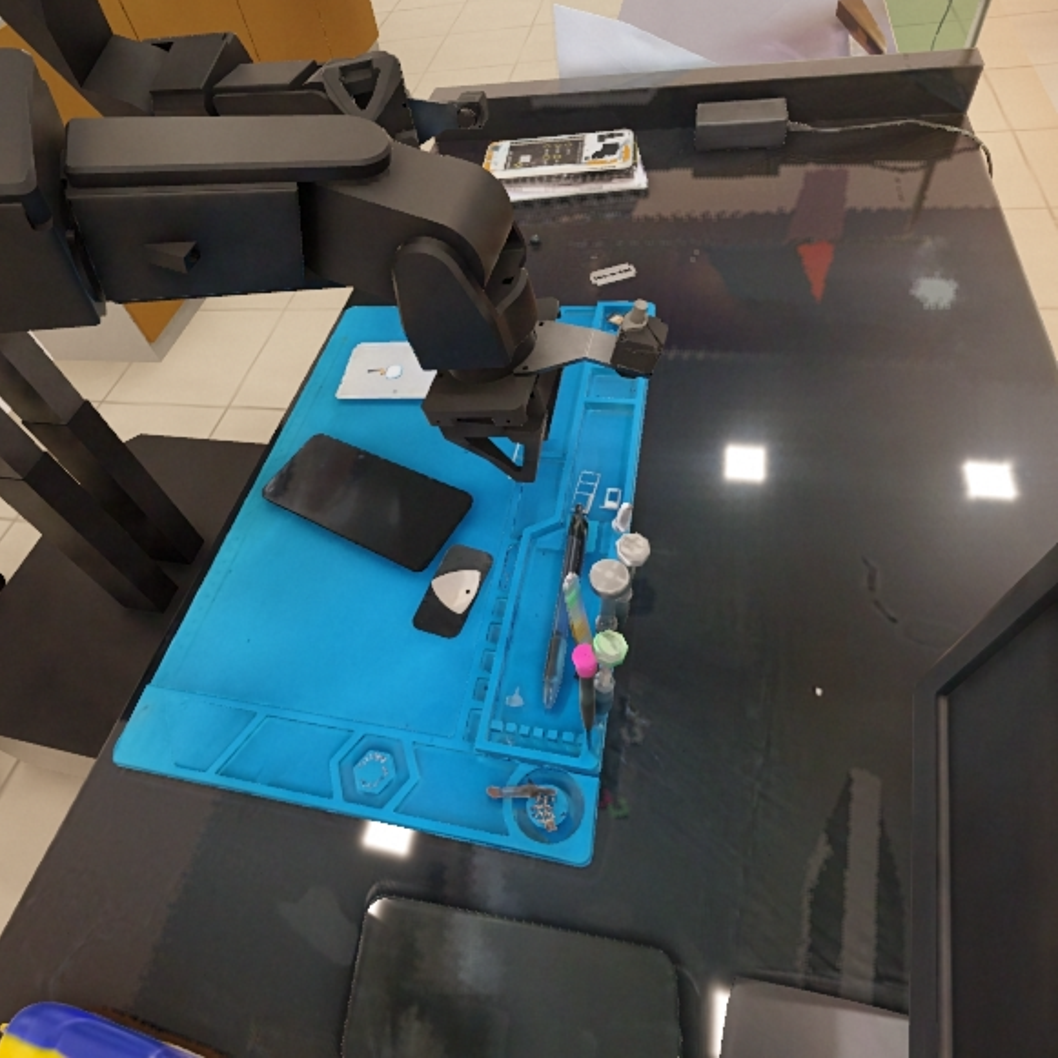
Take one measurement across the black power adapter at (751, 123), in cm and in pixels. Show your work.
True size: about 10.5 cm
Endpoints: (695, 126), (797, 122)
Size in the image = sqrt((797 - 695)^2 + (126 - 122)^2) = 102 px
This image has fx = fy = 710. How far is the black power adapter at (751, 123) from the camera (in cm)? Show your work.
Depth = focal length * true size / size in the image = 710 * 10.5 / 102 = 73.1 cm
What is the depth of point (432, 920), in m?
0.357
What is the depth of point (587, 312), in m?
0.647
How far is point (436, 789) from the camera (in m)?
0.404
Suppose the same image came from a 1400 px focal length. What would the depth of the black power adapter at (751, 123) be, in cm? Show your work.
Depth = focal length * true size / size in the image = 1400 * 10.5 / 102 = 144.1 cm
